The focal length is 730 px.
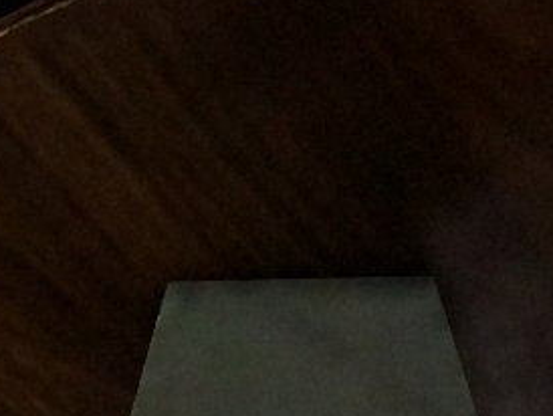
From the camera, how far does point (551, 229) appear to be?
0.13 meters

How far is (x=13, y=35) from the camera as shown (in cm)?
11.7

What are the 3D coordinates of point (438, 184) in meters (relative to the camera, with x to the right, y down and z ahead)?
(0.028, -0.004, 0.127)

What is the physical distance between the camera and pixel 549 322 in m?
0.14

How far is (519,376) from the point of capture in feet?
0.48

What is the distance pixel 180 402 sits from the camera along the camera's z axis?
106 mm

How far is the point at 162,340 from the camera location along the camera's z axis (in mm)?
120

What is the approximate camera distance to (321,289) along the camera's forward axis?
0.13m

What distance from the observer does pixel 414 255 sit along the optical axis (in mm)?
134

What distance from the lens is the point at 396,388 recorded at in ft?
0.35
